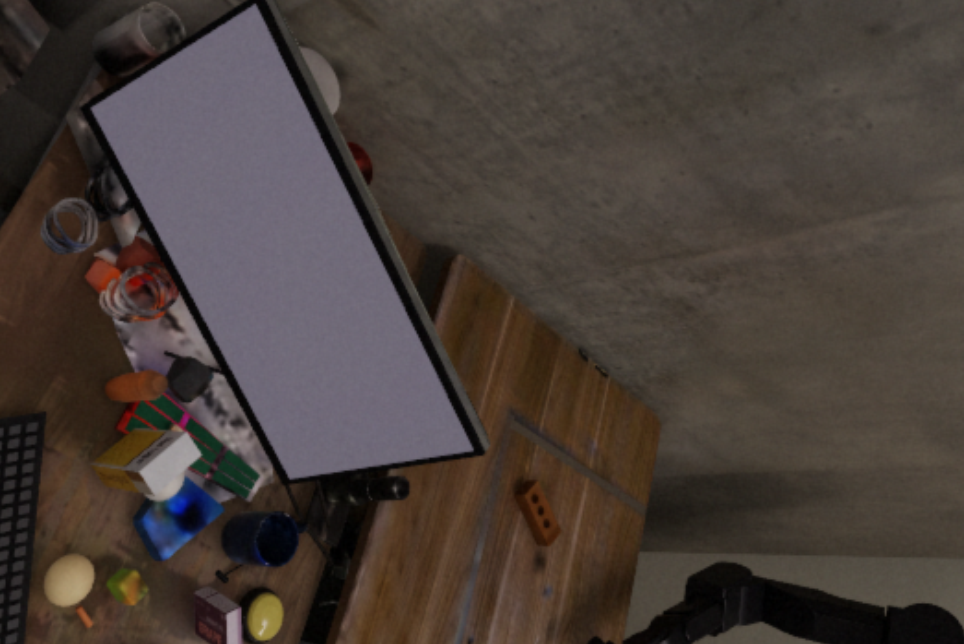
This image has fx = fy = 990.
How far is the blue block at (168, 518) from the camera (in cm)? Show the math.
Actual span ≈ 11.2 cm
Opposite edges: (142, 541), (202, 490)
Span in pixels = √((202 − 142)² + (541 − 490)²) = 79 px
Distance = focal length × actual span ÷ span in pixels = 990 × 11.2 ÷ 79 = 140.4 cm
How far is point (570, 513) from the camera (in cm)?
199.0
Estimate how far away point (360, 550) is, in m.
1.626
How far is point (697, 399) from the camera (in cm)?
213.7
